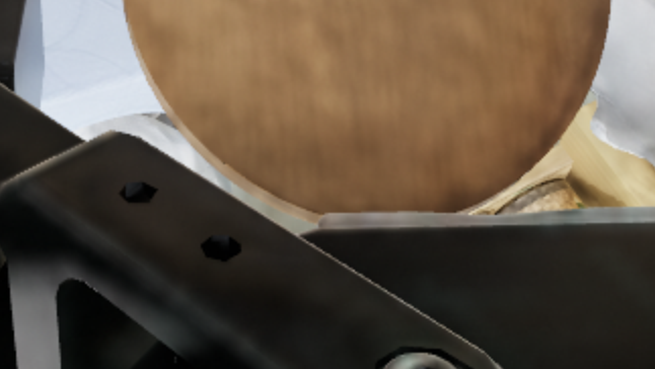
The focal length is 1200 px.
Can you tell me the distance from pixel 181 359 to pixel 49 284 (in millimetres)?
15

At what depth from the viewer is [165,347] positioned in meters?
0.088

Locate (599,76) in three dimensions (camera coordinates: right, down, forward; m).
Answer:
(0.055, -0.023, 0.256)

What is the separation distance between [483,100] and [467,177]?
0.034ft

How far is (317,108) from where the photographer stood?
155 mm

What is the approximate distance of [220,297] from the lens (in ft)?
0.268

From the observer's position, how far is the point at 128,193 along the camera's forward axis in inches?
3.61

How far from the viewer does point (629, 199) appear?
1.788ft

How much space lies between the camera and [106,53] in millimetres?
446

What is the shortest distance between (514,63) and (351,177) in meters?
0.027

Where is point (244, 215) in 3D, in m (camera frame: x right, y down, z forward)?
(-0.006, 0.002, 0.089)

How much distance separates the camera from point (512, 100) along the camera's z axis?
0.525 feet

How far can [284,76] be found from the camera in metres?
0.155

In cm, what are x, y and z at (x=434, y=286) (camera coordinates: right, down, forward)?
(0.8, 0.8, 9.5)

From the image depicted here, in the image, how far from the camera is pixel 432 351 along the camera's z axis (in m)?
0.080
